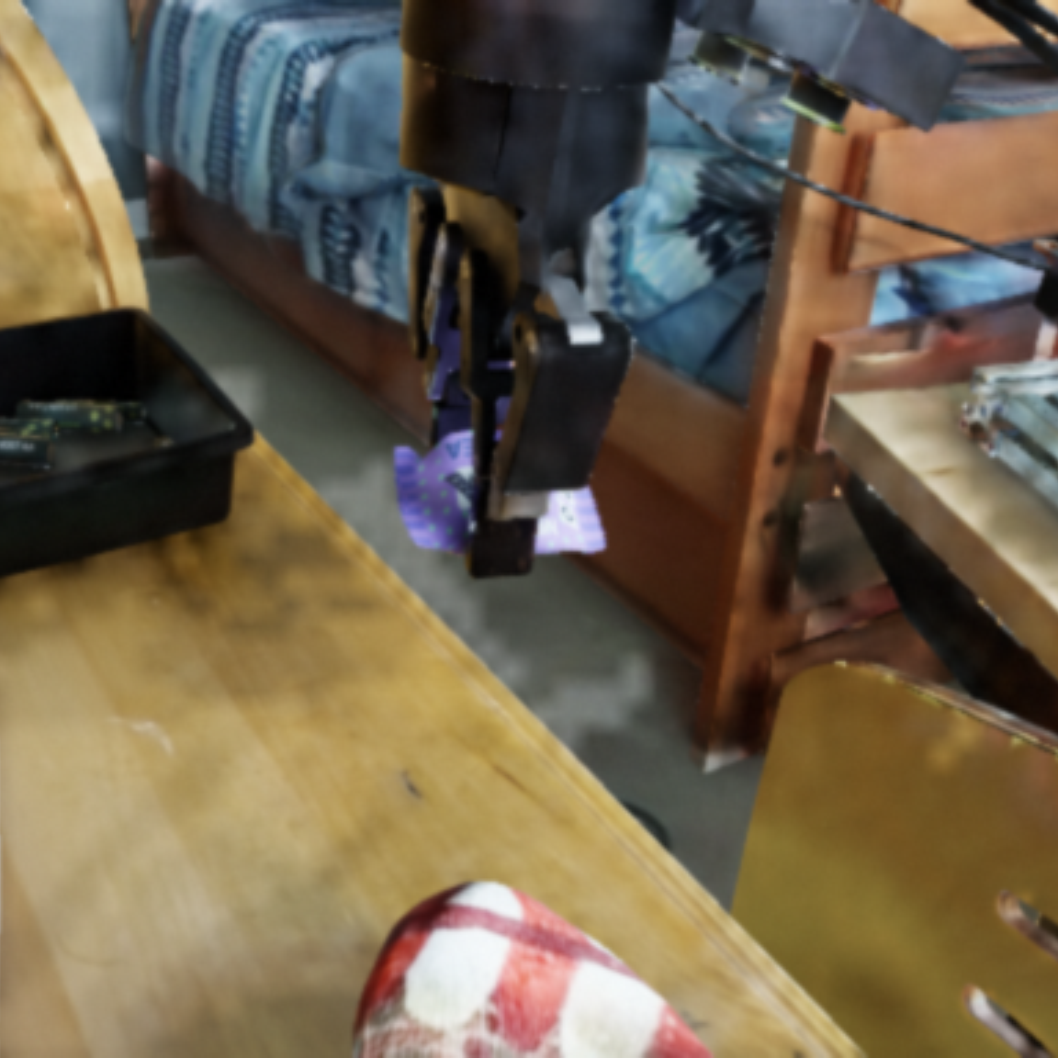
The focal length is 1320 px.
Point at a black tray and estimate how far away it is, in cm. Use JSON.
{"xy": [125, 354], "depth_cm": 69.1}
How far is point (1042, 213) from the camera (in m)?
1.435
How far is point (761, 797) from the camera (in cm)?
51.2
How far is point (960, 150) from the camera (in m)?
1.321
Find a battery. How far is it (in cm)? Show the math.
Location: (84, 420)
Opposite edges: (16, 417), (120, 417)
Span in pixels = 120 − 16 = 104 px
True span ≈ 5.1 cm
Depth = focal length × true span / span in pixels = 1320 × 5.1 / 104 = 64.7 cm
